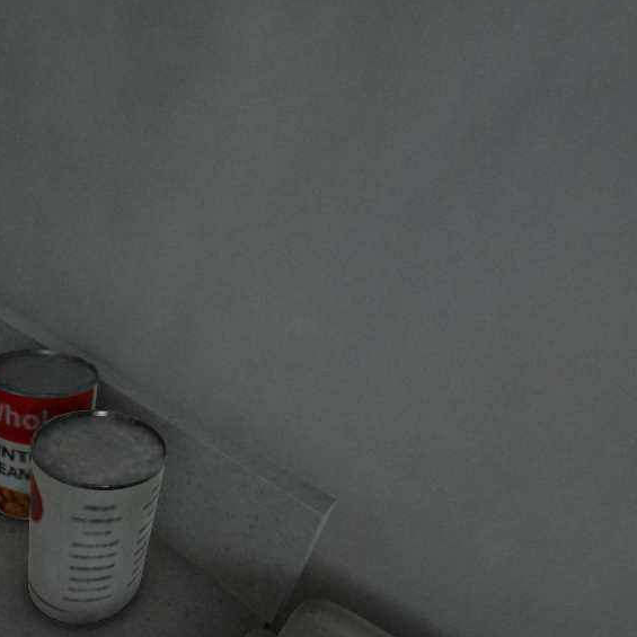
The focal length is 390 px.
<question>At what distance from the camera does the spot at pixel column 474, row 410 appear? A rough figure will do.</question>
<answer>21 cm</answer>
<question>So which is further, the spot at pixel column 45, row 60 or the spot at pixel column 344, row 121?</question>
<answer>the spot at pixel column 45, row 60</answer>
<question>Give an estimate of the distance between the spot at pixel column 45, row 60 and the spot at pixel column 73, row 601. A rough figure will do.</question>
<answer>37 cm</answer>
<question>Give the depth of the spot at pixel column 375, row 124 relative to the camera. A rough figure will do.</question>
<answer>22 cm</answer>
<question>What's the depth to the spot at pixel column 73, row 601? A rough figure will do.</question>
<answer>17 cm</answer>
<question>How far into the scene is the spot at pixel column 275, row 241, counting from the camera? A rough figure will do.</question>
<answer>24 cm</answer>
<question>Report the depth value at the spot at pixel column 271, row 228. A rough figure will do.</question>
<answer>24 cm</answer>
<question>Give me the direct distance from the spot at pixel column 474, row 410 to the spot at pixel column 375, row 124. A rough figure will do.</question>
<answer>14 cm</answer>
